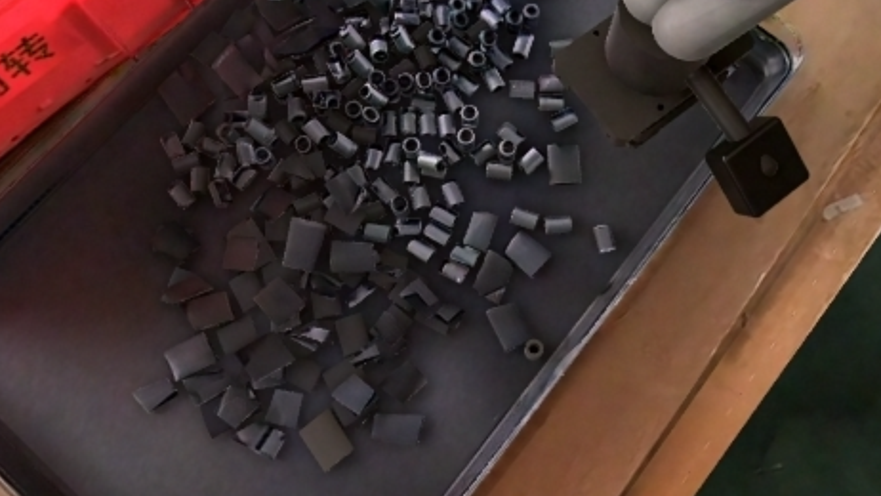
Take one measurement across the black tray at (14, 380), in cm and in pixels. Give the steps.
True size ≈ 40.4 cm
Edges: (153, 45), (528, 420)
Size in pixels = √((528 − 153)² + (420 − 45)²) = 530 px
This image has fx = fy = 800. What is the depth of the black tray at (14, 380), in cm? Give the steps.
Distance = focal length × true size / size in pixels = 800 × 40.4 / 530 = 61.0 cm
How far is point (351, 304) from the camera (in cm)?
58.3
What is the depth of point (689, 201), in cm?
58.2
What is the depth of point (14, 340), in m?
0.58
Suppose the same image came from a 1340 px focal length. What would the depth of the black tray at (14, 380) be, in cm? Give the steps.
Distance = focal length × true size / size in pixels = 1340 × 40.4 / 530 = 102.1 cm
